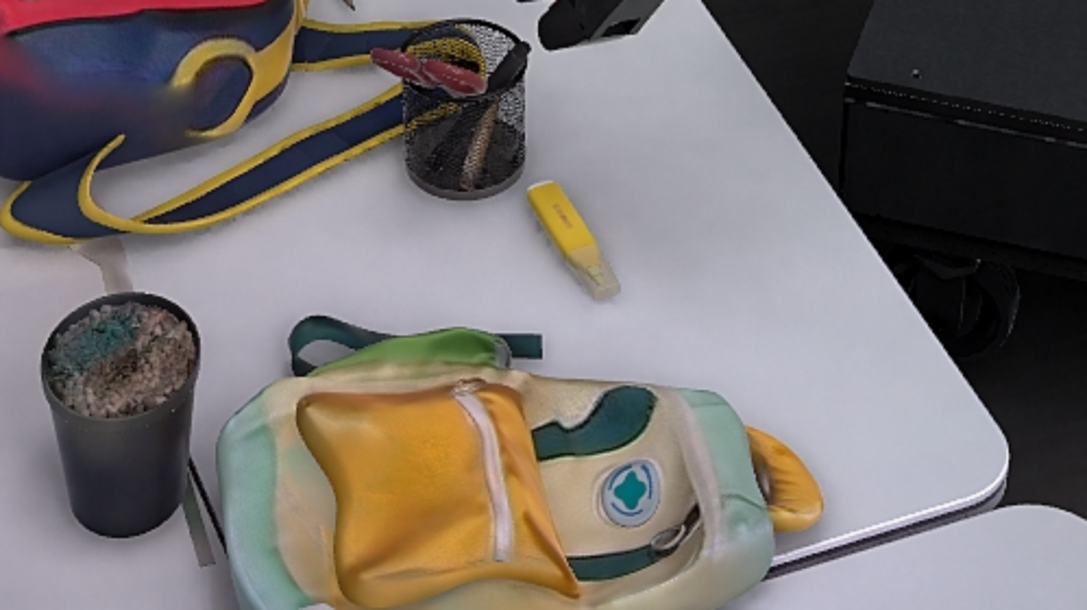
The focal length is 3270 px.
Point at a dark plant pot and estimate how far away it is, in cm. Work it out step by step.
Location: (129, 364)
Edges: (120, 291), (120, 538)
Size in pixels = 538 − 291 = 247 px
Physical size ≈ 15.6 cm
Distance = focal length × physical size / size in pixels = 3270 × 15.6 / 247 = 206.5 cm
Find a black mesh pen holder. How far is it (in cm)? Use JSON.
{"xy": [506, 173], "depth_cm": 230.6}
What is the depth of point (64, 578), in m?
2.040
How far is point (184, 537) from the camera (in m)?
2.066
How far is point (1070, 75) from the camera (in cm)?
289.3
